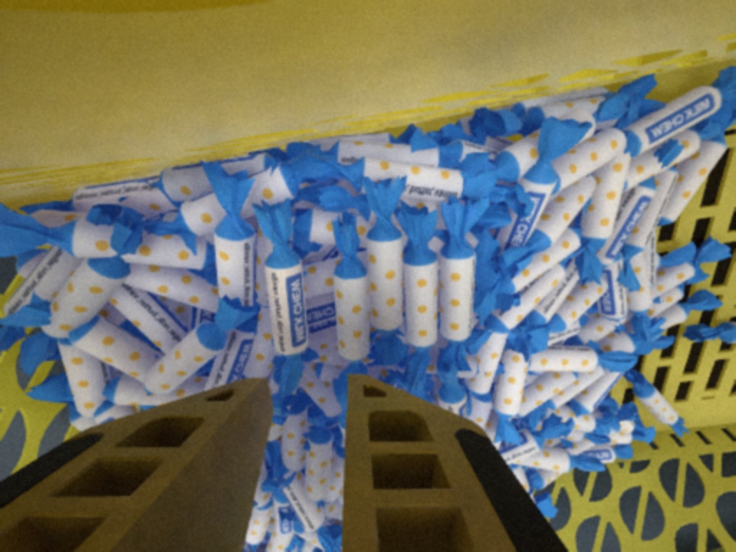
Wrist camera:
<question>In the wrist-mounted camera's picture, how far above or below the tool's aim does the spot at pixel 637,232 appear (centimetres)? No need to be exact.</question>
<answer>Roughly 2 centimetres up.</answer>
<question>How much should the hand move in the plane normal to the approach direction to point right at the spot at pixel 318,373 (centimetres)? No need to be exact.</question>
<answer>You'd move 1 centimetre left and 3 centimetres down.</answer>
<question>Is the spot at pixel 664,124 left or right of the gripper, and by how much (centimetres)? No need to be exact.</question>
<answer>Roughly 12 centimetres right.</answer>
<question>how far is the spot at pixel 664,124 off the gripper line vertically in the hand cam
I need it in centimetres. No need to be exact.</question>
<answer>That's 7 centimetres up, gripper frame.</answer>
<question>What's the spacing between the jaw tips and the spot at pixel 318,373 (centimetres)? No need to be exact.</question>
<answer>5 centimetres.</answer>
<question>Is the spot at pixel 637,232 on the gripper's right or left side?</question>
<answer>For the spot at pixel 637,232, it's right.</answer>
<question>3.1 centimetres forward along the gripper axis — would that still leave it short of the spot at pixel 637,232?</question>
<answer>yes</answer>
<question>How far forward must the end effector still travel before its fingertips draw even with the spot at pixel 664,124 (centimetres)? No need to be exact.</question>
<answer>Around 7 centimetres to go.</answer>
